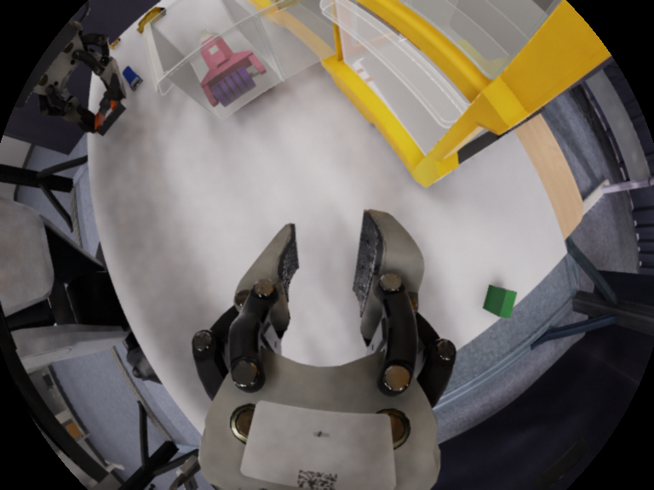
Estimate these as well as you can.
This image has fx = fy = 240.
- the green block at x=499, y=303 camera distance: 153 mm
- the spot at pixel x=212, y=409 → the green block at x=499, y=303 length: 201 mm
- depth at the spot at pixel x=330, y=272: 189 mm
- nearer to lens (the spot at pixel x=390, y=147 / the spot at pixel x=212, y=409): The spot at pixel x=212, y=409
